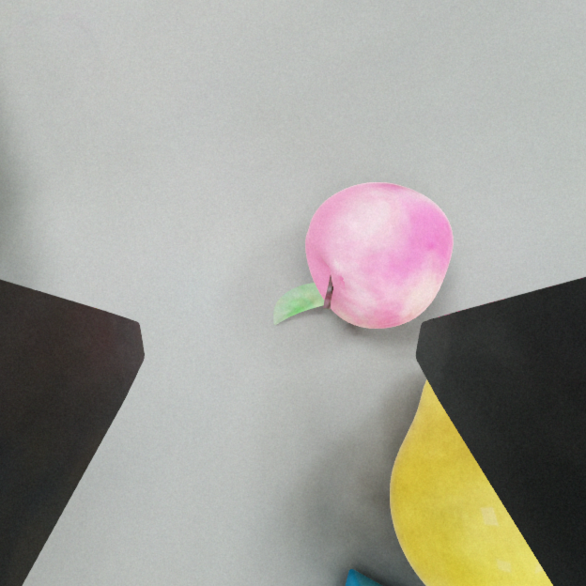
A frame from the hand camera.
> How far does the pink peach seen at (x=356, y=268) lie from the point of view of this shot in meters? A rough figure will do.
0.15 meters.
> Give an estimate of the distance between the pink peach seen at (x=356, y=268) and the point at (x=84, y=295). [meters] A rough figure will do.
0.16 meters.
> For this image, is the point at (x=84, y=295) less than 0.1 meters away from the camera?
No.
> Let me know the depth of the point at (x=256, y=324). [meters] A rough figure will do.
0.21 meters.
